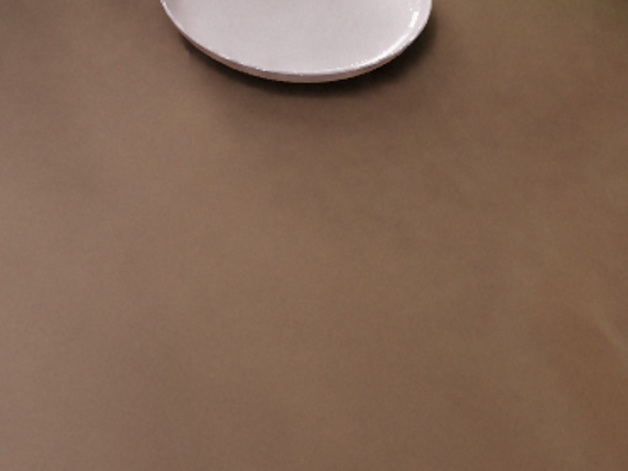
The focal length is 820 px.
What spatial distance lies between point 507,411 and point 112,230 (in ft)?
0.72

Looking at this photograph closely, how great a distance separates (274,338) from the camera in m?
0.40

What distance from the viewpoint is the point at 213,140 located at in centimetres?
47.5

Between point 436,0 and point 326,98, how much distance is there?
0.441 ft

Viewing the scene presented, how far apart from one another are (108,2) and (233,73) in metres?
0.10

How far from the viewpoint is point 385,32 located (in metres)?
0.54

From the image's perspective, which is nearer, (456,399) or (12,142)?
(456,399)

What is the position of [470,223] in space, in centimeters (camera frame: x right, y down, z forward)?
(8.8, -0.7, 45.6)

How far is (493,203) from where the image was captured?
0.47 m

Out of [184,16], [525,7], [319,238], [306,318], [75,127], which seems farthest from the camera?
[525,7]

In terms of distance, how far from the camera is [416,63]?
1.742 feet

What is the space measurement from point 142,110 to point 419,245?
182 millimetres

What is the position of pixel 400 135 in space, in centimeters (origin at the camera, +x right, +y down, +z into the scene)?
(5.3, -6.1, 49.1)

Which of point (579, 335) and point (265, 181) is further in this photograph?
point (265, 181)

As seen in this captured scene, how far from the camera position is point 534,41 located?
55.6cm

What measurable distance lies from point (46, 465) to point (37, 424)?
0.02 meters

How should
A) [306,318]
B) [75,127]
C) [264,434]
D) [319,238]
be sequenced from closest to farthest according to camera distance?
[264,434] → [306,318] → [319,238] → [75,127]

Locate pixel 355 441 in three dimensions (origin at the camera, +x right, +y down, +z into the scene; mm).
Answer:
(19, 93, 376)

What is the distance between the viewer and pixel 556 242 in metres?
0.45

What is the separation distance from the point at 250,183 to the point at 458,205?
0.389 ft

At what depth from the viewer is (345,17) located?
54.8 cm

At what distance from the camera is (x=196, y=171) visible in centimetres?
46.0
